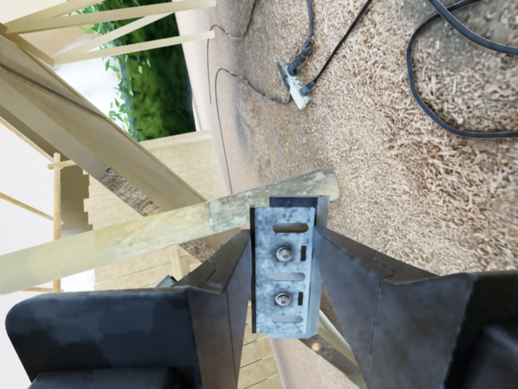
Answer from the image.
(1) How far does the TCP still need to travel forward to reach the level of the round wooden pole located at [200, 223]? Round it.
Solution: 35 centimeters
(2) How far off is the black cord located at [478, 41] from the hand's fingertips? Round it.
Solution: 27 centimeters
(3) The gripper needs to line up with the round wooden pole located at [200, 223]; what side-to-side move does that take? Round it.
Solution: 12 centimeters to the left
